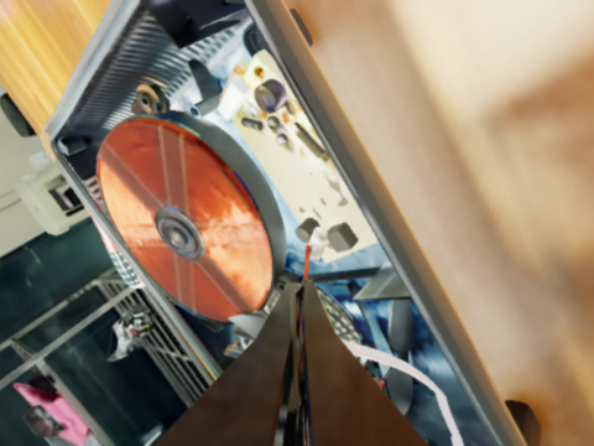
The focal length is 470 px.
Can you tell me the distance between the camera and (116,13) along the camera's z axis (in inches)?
8.15

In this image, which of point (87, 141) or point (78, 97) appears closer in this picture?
point (78, 97)

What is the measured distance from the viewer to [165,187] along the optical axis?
27.9 centimetres

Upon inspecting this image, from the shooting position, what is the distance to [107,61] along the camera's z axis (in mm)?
244

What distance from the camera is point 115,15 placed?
209 millimetres

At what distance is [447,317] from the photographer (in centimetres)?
19.6

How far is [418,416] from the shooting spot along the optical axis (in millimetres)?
280

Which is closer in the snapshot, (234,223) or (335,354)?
(335,354)

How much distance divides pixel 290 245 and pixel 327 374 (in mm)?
202

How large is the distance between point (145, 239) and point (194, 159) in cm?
10.6

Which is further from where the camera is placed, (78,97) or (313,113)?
(78,97)

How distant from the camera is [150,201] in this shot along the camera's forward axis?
297 millimetres

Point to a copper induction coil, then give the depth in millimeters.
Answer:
[161,196], 287 millimeters

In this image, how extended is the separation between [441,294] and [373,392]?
0.126m

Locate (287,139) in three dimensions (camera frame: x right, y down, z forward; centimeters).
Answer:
(-0.4, -3.9, 21.8)

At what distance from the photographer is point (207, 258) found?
11.75 inches

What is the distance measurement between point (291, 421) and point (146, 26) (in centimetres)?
18.4

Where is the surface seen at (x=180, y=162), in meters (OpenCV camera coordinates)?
(-0.063, -0.033, 0.257)
